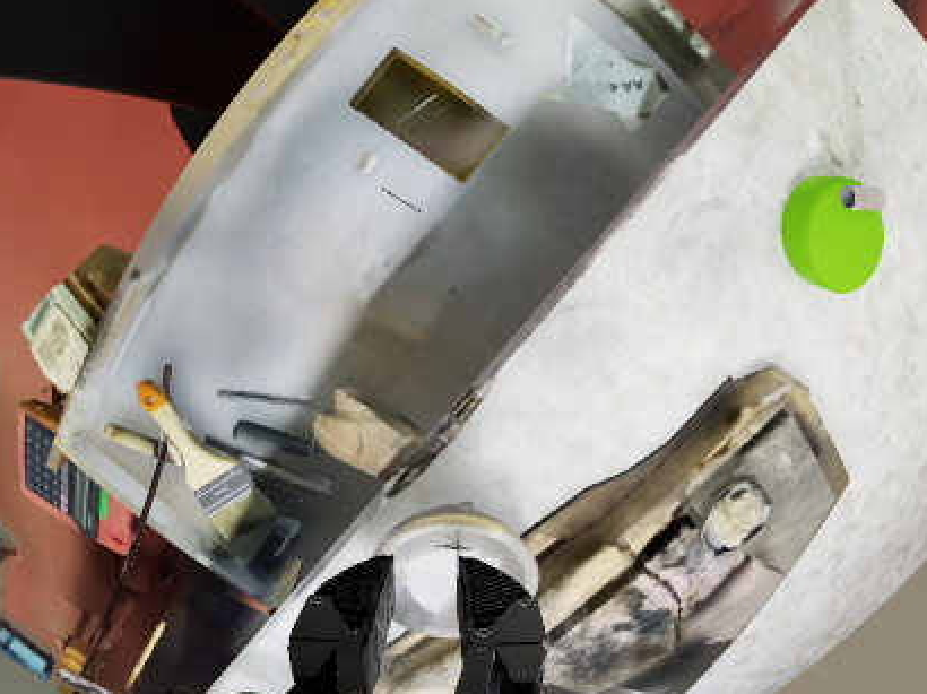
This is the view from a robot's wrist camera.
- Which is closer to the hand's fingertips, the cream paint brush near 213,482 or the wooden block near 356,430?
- the wooden block
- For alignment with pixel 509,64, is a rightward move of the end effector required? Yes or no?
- yes
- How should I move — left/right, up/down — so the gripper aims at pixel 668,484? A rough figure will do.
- 5 inches to the right, then 1 inch up
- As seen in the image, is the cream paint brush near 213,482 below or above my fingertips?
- above
